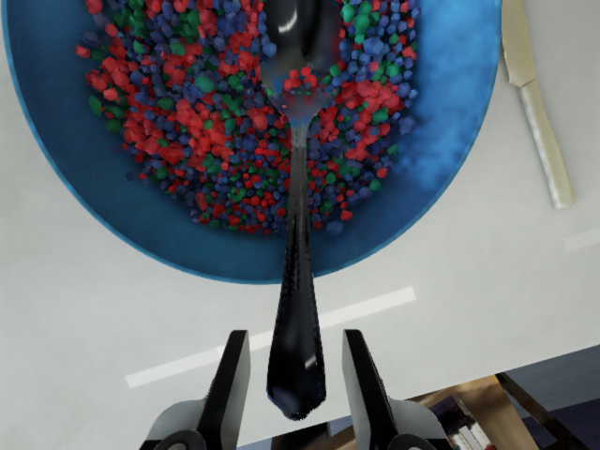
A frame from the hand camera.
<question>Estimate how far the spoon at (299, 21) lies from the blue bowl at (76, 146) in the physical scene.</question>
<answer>11.7 cm</answer>
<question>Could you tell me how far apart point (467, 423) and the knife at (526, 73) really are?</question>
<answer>36.8 cm</answer>
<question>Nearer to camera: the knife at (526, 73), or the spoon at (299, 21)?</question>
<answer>the spoon</answer>
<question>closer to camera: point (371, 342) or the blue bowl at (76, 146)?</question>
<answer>the blue bowl at (76, 146)</answer>
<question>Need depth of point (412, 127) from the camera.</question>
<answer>11.7 cm</answer>
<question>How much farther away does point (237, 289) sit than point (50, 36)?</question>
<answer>7.5 cm</answer>
